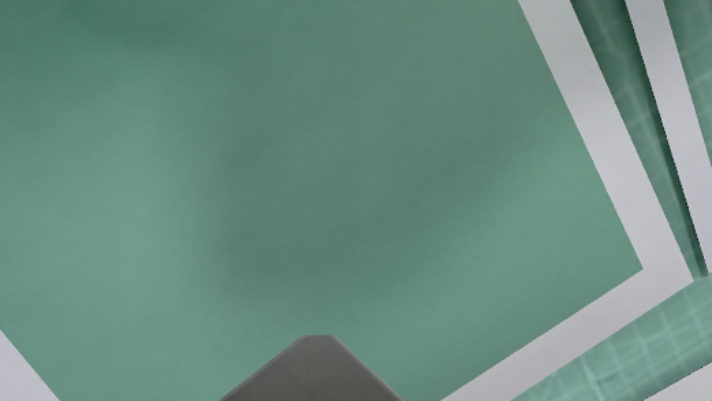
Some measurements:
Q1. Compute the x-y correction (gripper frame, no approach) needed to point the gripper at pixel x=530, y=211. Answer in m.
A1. Right 0.061 meters, down 0.058 meters.

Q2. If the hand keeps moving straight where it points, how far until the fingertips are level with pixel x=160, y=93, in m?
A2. 0.165 meters.

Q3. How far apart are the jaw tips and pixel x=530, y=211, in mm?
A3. 203 millimeters.

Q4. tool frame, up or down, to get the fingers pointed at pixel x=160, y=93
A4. Down.

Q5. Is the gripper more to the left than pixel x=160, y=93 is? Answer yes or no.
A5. No.

